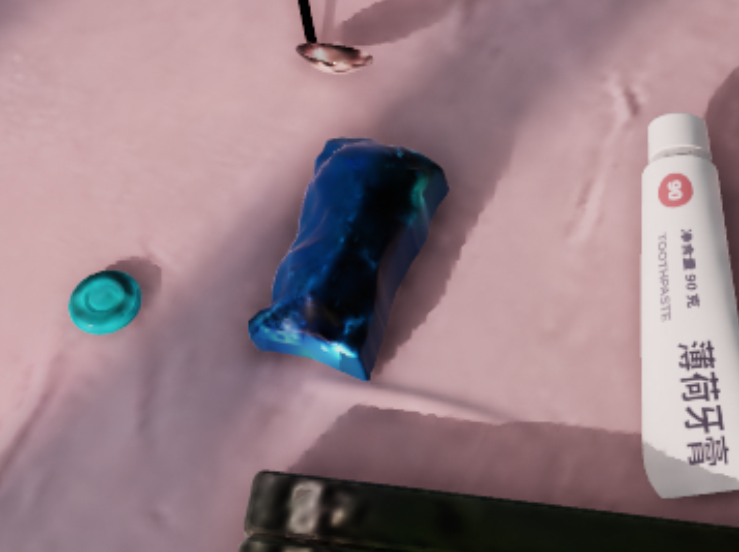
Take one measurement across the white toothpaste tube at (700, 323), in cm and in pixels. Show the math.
Actual size ≈ 4.2 cm
Edges: (642, 333), (738, 317)
Apparent size = √((738 − 642)² + (333 − 317)²) = 97 px
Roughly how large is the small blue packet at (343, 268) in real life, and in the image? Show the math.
Actual size ≈ 10.3 cm
Edges: (307, 357), (393, 146)
Apparent size = √((393 − 307)² + (357 − 146)²) = 228 px
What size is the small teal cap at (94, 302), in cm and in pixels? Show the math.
Actual size ≈ 3.2 cm
Edges: (68, 302), (142, 302)
Apparent size = 142 − 68 = 74 px
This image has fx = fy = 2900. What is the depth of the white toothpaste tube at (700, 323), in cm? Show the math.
Distance = focal length × actual size ÷ apparent size = 2900 × 4.2 ÷ 97 = 125.6 cm
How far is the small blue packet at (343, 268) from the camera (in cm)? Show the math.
Distance = focal length × actual size ÷ apparent size = 2900 × 10.3 ÷ 228 = 131.0 cm
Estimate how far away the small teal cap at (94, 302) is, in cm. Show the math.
Distance = focal length × actual size ÷ apparent size = 2900 × 3.2 ÷ 74 = 125.4 cm
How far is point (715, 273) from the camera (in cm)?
125.4
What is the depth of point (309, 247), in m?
1.243
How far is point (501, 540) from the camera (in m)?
1.185
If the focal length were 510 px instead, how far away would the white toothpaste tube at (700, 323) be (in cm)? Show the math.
Distance = focal length × actual size ÷ apparent size = 510 × 4.2 ÷ 97 = 22.1 cm
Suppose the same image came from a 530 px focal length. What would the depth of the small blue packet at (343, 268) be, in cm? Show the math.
Distance = focal length × actual size ÷ apparent size = 530 × 10.3 ÷ 228 = 23.9 cm
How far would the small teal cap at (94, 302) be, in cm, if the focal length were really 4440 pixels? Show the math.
Distance = focal length × actual size ÷ apparent size = 4440 × 3.2 ÷ 74 = 192.0 cm
